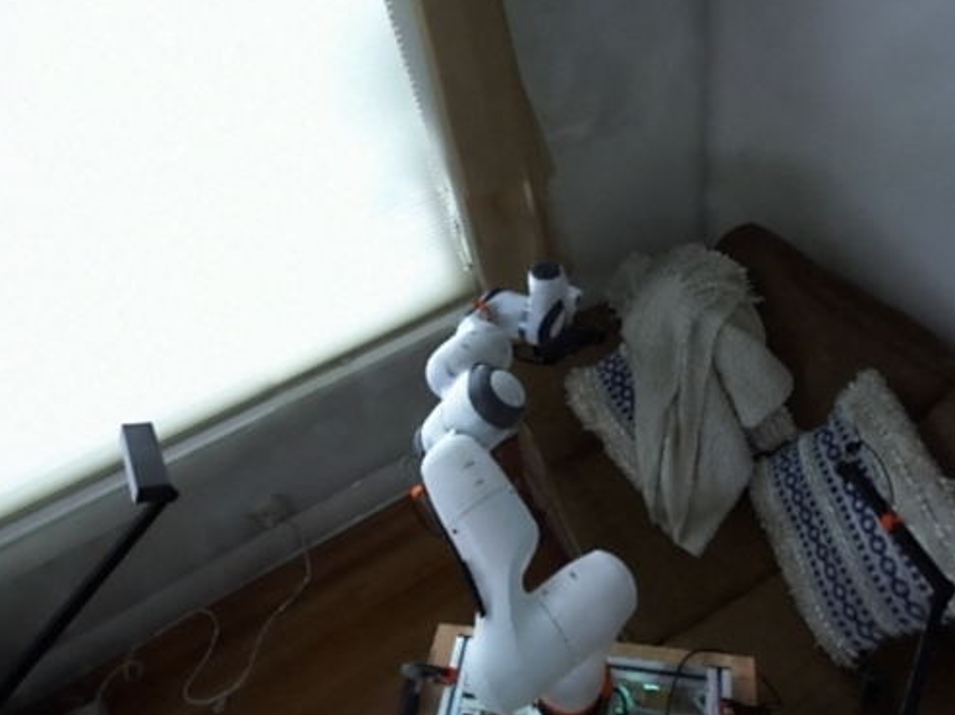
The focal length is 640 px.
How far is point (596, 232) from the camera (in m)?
2.123
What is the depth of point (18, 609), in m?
1.770
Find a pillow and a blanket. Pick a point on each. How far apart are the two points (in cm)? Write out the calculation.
Pillow: pixel (613, 418), depth ≈ 164.5 cm
Blanket: pixel (679, 348), depth ≈ 157.6 cm
Difference across the image ≈ 24.3 cm
Depth difference = 164.5 − 157.6 = 6.9 cm
Straight-line distance = √(difference across the image² + depth difference²) = √(24.3² + 6.9²) = 25.3 cm
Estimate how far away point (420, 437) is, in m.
1.037
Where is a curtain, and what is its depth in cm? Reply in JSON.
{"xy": [478, 87], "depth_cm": 132.7}
